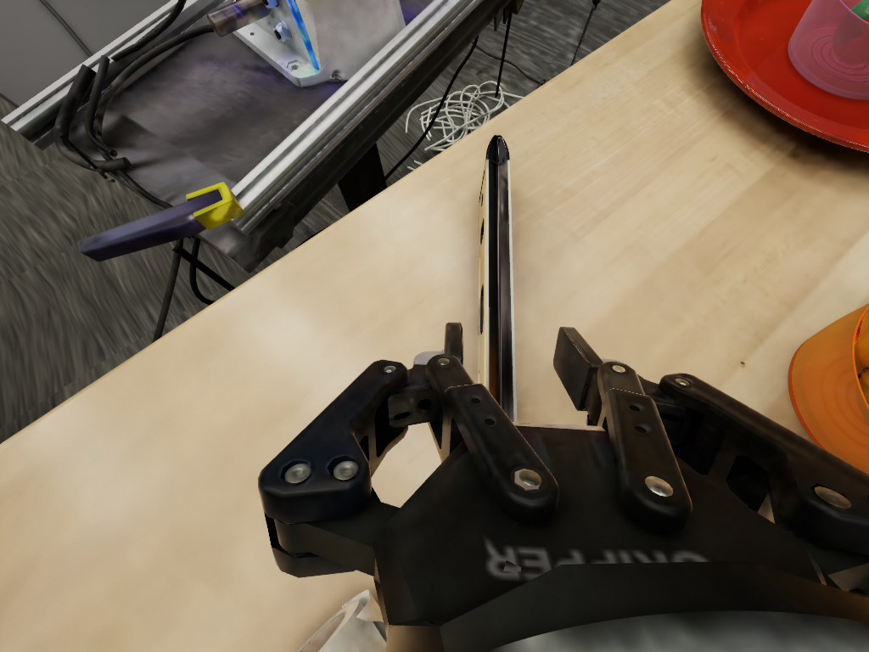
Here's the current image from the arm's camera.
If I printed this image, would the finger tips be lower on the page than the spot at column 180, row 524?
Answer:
nope
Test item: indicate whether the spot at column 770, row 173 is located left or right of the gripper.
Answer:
right
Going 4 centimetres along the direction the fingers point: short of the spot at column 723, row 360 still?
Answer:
yep
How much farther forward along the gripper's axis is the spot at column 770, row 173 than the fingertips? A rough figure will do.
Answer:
roughly 6 inches
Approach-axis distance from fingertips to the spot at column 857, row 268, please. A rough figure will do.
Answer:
roughly 4 inches
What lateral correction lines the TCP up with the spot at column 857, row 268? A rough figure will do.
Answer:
right: 10 inches
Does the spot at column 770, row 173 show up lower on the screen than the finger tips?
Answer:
nope
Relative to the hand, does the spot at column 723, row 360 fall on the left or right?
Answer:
right
